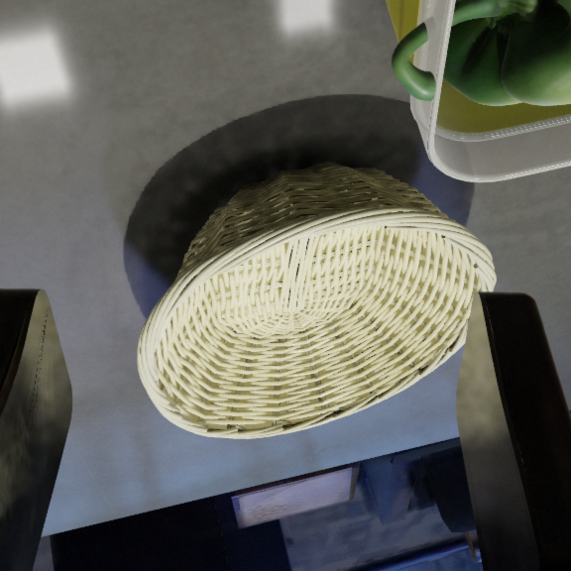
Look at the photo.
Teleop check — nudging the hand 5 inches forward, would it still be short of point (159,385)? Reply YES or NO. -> YES
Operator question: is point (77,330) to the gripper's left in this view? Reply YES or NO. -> YES
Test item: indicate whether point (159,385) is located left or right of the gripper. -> The lateral correction needed for point (159,385) is to the left.
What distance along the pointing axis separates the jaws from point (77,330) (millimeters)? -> Along the gripper's pointing direction, point (77,330) lies ahead of the fingertips by 237 millimeters.
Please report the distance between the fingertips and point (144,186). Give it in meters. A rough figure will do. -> The gap between the jaw tips and point (144,186) is about 0.25 meters.
